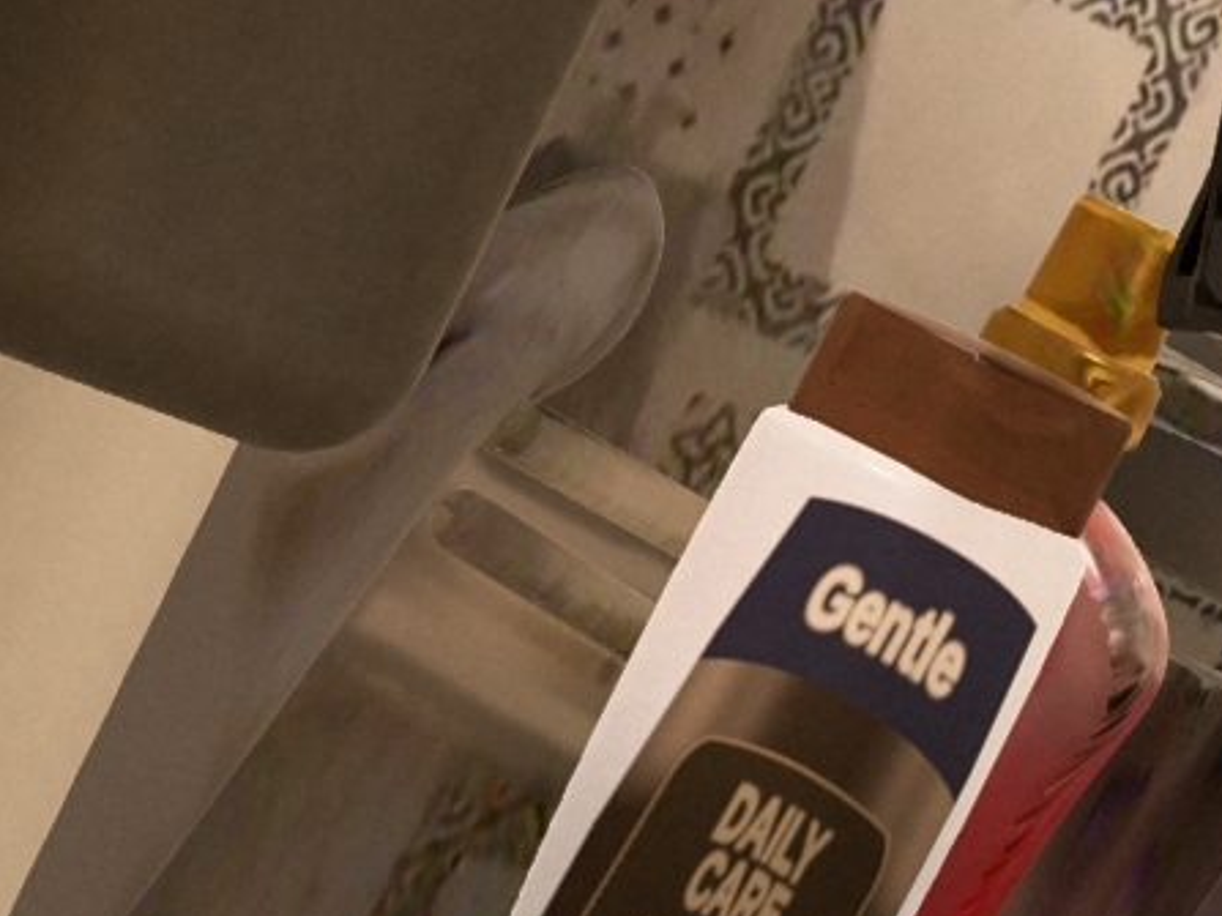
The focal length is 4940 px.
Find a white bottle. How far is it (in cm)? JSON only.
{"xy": [742, 791], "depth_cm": 101.0}
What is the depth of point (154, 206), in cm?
71.7
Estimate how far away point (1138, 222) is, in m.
1.095
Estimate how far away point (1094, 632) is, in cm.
108.5
